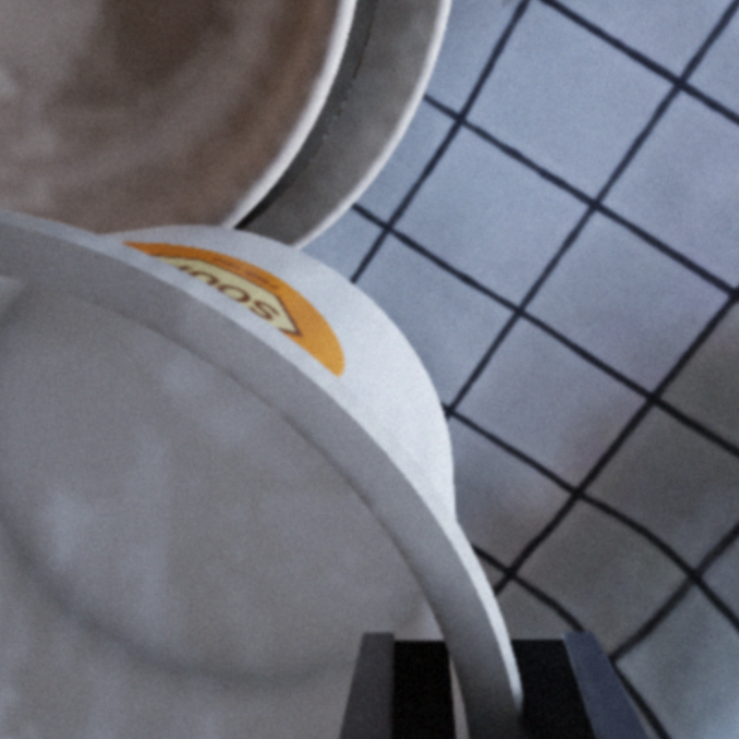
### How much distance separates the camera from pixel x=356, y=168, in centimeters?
21.8 centimeters

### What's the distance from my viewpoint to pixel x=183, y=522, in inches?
7.9 inches

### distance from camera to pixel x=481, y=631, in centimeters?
10.8 centimeters

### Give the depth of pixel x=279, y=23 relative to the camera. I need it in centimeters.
21.0 centimeters

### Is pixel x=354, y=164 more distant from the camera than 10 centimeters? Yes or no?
yes

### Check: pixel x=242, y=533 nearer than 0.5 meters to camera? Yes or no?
yes

